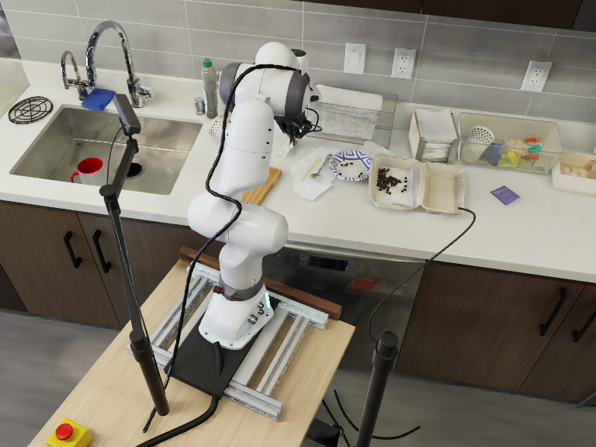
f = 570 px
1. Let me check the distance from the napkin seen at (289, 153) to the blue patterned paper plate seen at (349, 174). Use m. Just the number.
0.23
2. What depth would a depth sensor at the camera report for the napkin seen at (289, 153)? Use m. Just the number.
2.01
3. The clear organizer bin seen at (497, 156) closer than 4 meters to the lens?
Yes
